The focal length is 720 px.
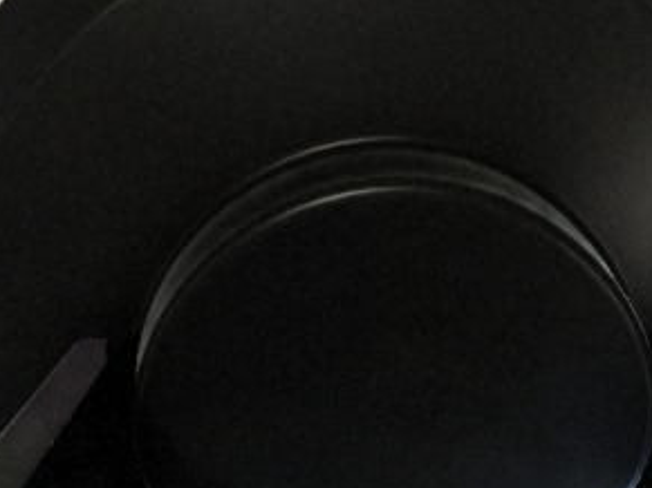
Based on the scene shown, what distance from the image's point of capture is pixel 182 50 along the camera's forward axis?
80 mm

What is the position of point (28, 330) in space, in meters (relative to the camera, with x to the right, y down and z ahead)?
(-0.038, 0.011, 0.093)

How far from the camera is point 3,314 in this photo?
0.092m

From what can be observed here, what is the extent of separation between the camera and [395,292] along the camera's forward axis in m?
0.077

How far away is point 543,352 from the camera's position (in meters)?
0.079

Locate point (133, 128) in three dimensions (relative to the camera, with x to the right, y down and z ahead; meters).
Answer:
(-0.022, -0.013, 0.083)

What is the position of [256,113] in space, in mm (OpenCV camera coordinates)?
(-8, -14, 82)

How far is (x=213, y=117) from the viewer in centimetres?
8.2

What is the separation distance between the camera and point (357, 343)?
3.13 inches

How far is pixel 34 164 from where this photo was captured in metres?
0.085

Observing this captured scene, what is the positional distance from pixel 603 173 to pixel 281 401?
0.150 feet

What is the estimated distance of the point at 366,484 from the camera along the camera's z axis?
0.286ft

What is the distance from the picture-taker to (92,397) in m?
0.075

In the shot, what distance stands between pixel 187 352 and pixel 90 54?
34mm
